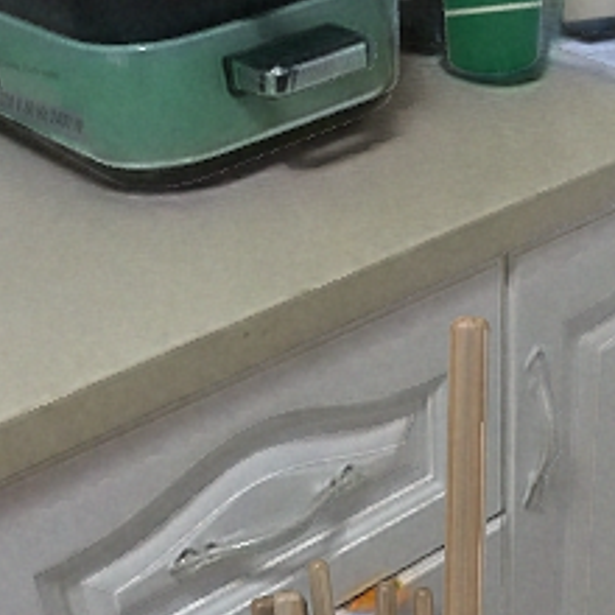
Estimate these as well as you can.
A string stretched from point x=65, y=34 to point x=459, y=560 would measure 68.3 cm.
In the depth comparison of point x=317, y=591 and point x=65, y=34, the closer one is point x=317, y=591.
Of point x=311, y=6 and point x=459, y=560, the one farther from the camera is point x=311, y=6.
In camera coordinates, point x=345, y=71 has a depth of 79.5 cm.
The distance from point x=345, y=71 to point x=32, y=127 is 24.3 cm.
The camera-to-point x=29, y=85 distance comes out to 86.2 cm.
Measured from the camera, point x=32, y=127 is 89.4 cm away.
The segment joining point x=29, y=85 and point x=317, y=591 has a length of 65.7 cm.
